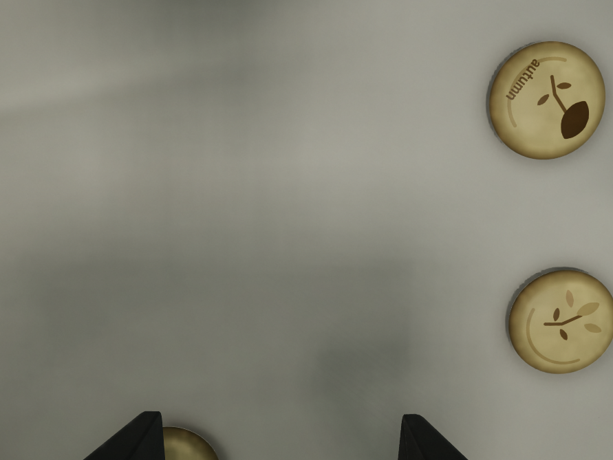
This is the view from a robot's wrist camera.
The camera is separated from the spot at <139, 434> by 0.097 meters.
The actual distance between the beige disc near <575, 315> and the spot at <143, 427> is close to 0.099 meters.
The estimated distance from the spot at <113, 455> to the spot at <426, 454> is 0.042 meters.
